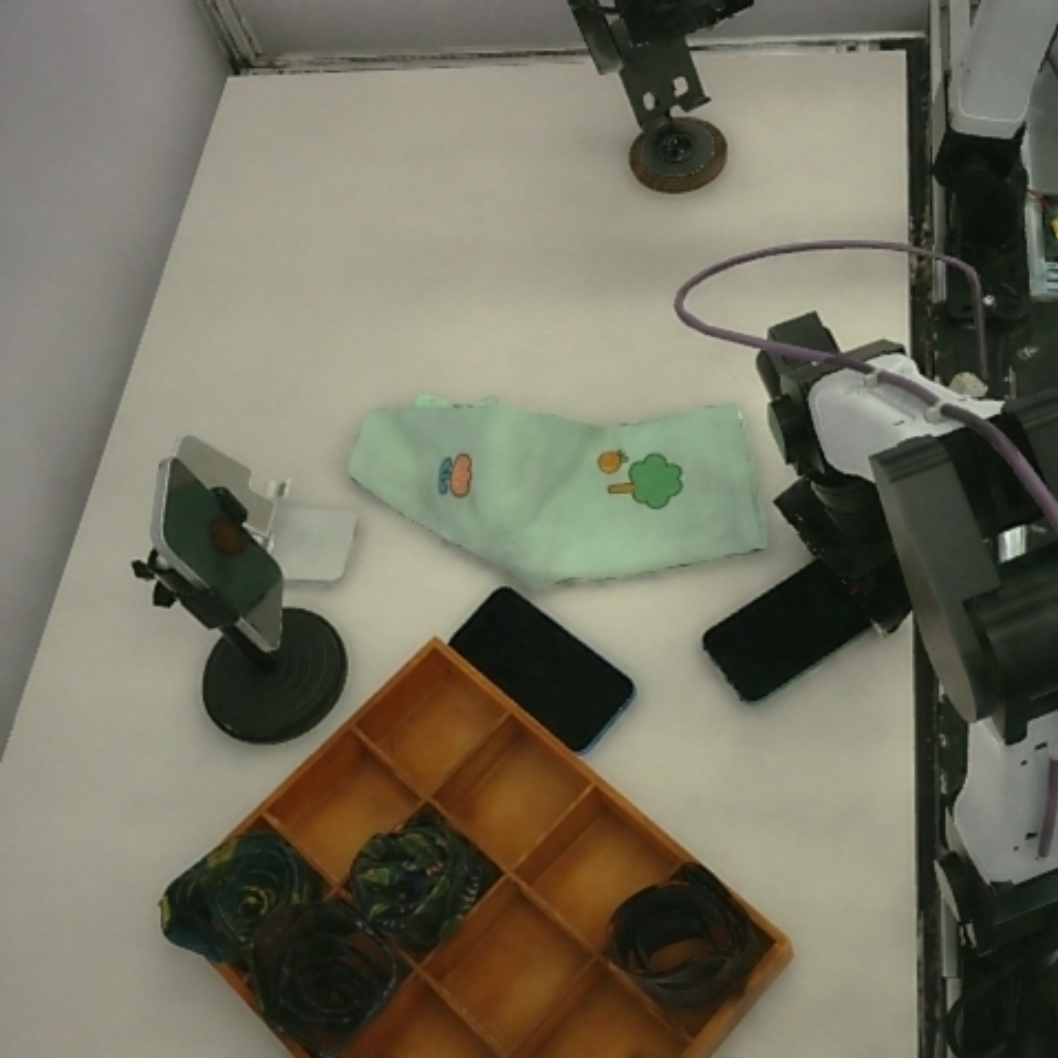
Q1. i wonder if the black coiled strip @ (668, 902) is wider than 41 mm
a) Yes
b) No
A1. a

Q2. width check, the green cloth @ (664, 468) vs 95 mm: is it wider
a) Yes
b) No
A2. a

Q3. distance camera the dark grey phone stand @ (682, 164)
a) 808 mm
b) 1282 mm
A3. b

